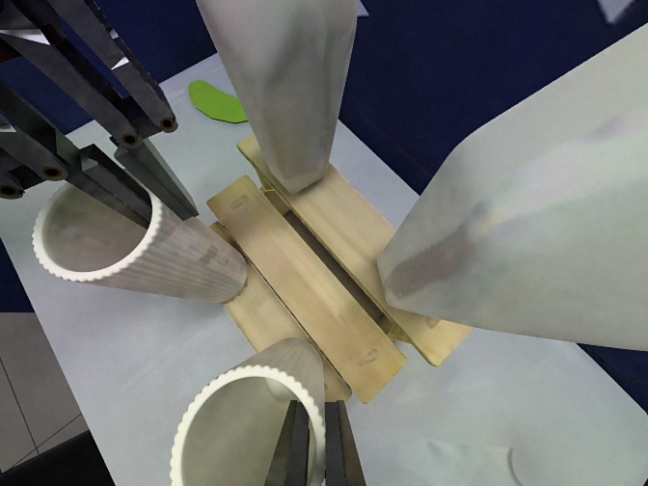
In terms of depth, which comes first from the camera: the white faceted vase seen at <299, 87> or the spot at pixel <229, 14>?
I'd say the spot at pixel <229, 14>.

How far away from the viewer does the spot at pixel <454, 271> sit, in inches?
I'd say 3.5 in.

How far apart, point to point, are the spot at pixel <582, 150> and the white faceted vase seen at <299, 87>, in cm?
roughly 12.1 cm

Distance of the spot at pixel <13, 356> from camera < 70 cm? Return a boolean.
false

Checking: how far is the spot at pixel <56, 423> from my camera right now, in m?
The camera is 0.967 m from the spot at pixel <56, 423>.

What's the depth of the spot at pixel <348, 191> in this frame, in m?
Roughly 0.265 m from the viewpoint.

